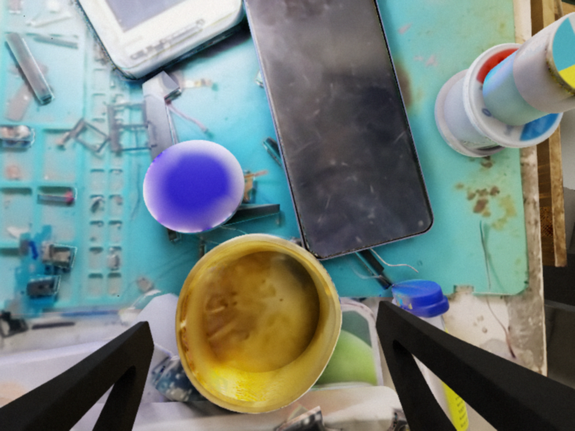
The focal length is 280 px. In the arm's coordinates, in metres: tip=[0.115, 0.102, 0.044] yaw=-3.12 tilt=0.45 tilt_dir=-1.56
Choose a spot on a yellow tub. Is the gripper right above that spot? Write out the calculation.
Yellow tub: at (285, 314)
Going straight down, the gripper lands at: (266, 300)
Offset right in the picture ~ 0.010 m
Offset up in the picture ~ -0.007 m
Picture right, in the arm's axes = (cos(yaw), sin(yaw)) = (cos(-3.12), sin(-3.12)) = (-1.000, -0.022)
Picture up, in the arm's axes = (-sin(yaw), cos(yaw)) = (0.022, -1.000)
Move = offset right * picture right + offset up * picture up = 0.010 * (-1.000, -0.022) + (-0.007) * (0.022, -1.000) = (-0.010, 0.007) m
New position = tip + move = (0.115, 0.102) + (-0.010, 0.007) = (0.105, 0.109) m
Distance to move = sqrt((-0.010)**2 + 0.007**2) = 0.012 m
Lined up (within 0.02 m)? 0.012 < 0.02, so yes
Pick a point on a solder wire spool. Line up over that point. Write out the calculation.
Solder wire spool: at (468, 124)
Going straight down, the gripper lands at: (266, 300)
Offset right in the picture ~ 0.115 m
Offset up in the picture ~ 0.092 m
Picture right, in the arm's axes = (cos(yaw), sin(yaw)) = (cos(-3.12), sin(-3.12)) = (-1.000, -0.022)
Picture up, in the arm's axes = (-sin(yaw), cos(yaw)) = (0.022, -1.000)
Move = offset right * picture right + offset up * picture up = 0.115 * (-1.000, -0.022) + 0.092 * (0.022, -1.000) = (-0.113, -0.095) m
New position = tip + move = (0.115, 0.102) + (-0.113, -0.095) = (0.002, 0.007) m
Distance to move = sqrt((-0.113)**2 + (-0.095)**2) = 0.148 m
Lined up to begin with (within 0.02 m)? 0.148 >= 0.02, so no
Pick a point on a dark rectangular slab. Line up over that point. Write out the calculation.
Dark rectangular slab: at (398, 86)
Going straight down, the gripper lands at: (266, 300)
Offset right in the picture ~ 0.080 m
Offset up in the picture ~ 0.117 m
Picture right, in the arm's axes = (cos(yaw), sin(yaw)) = (cos(-3.12), sin(-3.12)) = (-1.000, -0.022)
Picture up, in the arm's axes = (-sin(yaw), cos(yaw)) = (0.022, -1.000)
Move = offset right * picture right + offset up * picture up = 0.080 * (-1.000, -0.022) + 0.117 * (0.022, -1.000) = (-0.077, -0.119) m
New position = tip + move = (0.115, 0.102) + (-0.077, -0.119) = (0.038, -0.017) m
Distance to move = sqrt((-0.077)**2 + (-0.119)**2) = 0.142 m
Lined up to begin with (within 0.02 m)? 0.142 >= 0.02, so no
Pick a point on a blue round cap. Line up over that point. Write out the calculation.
Blue round cap: at (178, 201)
Going straight down, the gripper lands at: (266, 300)
Offset right in the picture ~ -0.041 m
Offset up in the picture ~ 0.052 m
Picture right, in the arm's axes = (cos(yaw), sin(yaw)) = (cos(-3.12), sin(-3.12)) = (-1.000, -0.022)
Picture up, in the arm's axes = (-sin(yaw), cos(yaw)) = (0.022, -1.000)
Move = offset right * picture right + offset up * picture up = -0.041 * (-1.000, -0.022) + 0.052 * (0.022, -1.000) = (0.042, -0.051) m
New position = tip + move = (0.115, 0.102) + (0.042, -0.051) = (0.157, 0.051) m
Distance to move = sqrt(0.042**2 + (-0.051)**2) = 0.066 m
Lined up to begin with (within 0.02 m)? 0.066 >= 0.02, so no
